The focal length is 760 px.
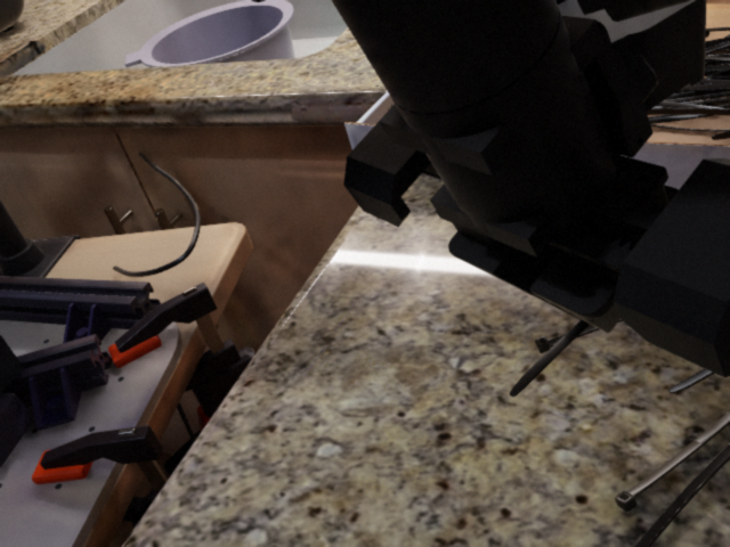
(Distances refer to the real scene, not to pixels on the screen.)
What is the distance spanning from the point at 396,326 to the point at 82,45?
38.88 inches

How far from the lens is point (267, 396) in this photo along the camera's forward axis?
0.43 m

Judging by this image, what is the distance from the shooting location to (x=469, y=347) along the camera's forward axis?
42.1cm

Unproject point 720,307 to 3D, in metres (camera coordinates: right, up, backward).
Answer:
(0.097, -0.009, -0.207)

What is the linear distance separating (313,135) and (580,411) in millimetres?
517

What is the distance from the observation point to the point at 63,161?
1.01 metres

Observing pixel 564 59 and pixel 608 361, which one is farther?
pixel 608 361

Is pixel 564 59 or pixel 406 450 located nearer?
pixel 564 59

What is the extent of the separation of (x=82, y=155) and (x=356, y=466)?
0.75 metres

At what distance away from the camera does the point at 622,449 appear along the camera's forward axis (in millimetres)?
346

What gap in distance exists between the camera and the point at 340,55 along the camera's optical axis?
31.79 inches

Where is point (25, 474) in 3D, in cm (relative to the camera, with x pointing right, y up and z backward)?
(-23.8, -14.1, -53.5)

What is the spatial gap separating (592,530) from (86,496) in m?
0.34

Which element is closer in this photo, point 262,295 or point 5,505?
point 5,505

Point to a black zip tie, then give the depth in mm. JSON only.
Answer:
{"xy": [527, 378], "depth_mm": 315}

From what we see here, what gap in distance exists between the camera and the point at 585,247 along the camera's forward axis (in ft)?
0.84

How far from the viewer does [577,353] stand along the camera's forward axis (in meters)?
0.40

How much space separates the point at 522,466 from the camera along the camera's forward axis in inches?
13.84
